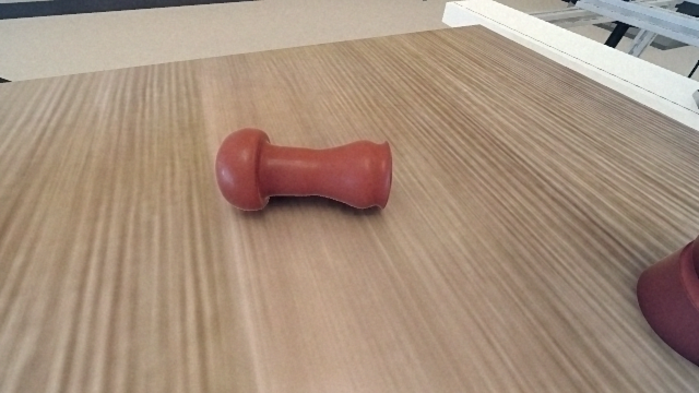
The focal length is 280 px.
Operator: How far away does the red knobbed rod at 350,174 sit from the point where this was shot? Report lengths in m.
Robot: Approx. 0.090 metres.
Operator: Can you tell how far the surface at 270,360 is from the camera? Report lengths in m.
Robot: Approx. 0.072 metres.
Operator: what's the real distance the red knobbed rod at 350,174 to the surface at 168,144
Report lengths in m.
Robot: Approx. 0.092 metres.
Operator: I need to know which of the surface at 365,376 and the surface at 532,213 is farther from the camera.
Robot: The surface at 532,213.
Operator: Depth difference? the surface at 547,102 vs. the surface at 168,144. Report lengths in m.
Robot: Approx. 0.036 metres.
